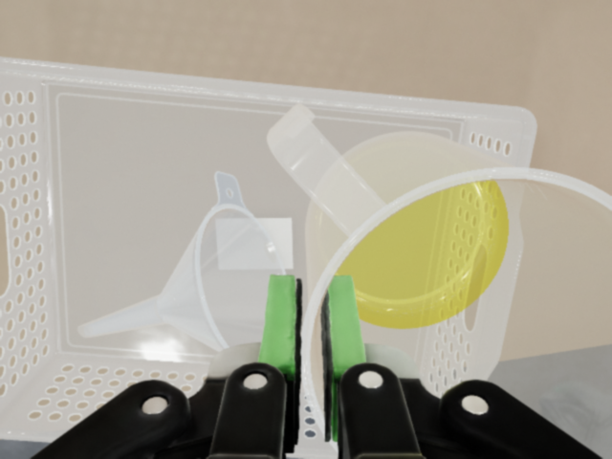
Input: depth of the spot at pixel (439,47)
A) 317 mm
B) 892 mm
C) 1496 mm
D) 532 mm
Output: A
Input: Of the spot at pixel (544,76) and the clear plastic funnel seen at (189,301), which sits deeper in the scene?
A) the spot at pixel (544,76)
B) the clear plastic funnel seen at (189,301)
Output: A
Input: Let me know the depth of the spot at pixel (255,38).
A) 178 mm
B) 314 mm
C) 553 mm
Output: B
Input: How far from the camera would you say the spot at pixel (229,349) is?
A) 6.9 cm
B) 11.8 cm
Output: B
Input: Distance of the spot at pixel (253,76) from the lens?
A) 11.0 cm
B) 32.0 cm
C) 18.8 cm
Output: B
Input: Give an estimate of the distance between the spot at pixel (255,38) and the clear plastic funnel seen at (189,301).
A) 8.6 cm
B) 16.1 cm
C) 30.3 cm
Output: B
